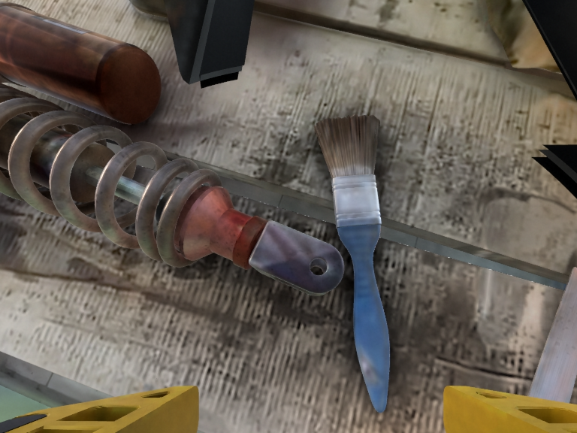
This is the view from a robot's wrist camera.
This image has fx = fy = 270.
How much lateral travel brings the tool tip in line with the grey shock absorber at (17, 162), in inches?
Close to 5.6 in to the left.

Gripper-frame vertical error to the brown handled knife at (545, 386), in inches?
It's 1.4 in down in the gripper's frame.

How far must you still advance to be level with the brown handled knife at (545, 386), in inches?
About 2.4 in.

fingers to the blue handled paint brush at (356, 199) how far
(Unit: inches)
Close to 4.4 in.

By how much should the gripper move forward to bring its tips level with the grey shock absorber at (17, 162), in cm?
About 5.2 cm, forward only.

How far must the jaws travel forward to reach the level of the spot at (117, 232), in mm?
The spot at (117, 232) is 56 mm ahead.

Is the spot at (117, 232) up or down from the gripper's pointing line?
Move up.

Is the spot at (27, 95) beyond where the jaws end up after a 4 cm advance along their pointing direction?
yes

